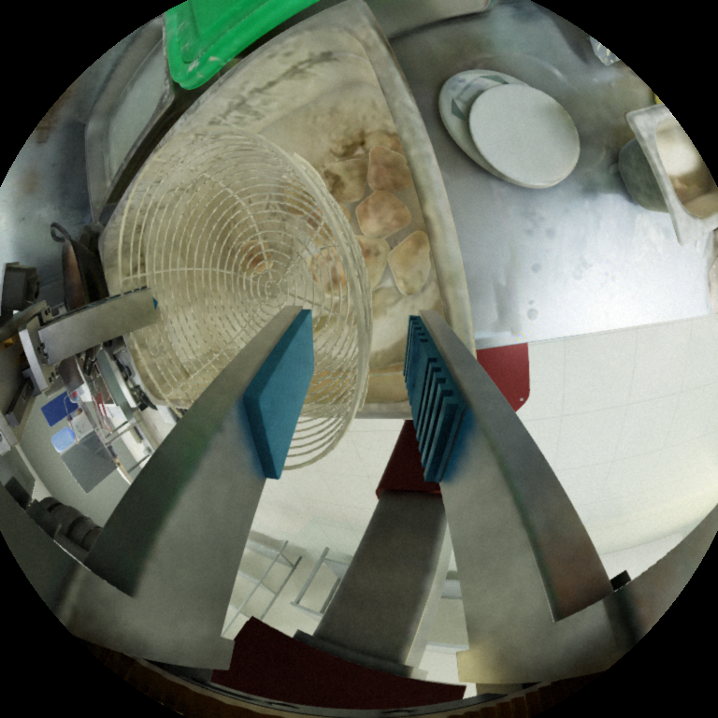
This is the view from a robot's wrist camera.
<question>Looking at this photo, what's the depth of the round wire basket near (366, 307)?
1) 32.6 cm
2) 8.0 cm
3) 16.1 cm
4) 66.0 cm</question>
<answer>2</answer>
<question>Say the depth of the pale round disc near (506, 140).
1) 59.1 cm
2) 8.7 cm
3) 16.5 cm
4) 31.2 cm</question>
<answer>3</answer>
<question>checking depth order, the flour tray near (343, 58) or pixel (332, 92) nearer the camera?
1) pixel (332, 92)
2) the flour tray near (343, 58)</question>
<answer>2</answer>
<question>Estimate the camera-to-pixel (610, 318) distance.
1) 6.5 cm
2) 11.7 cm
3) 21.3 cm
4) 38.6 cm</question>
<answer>3</answer>
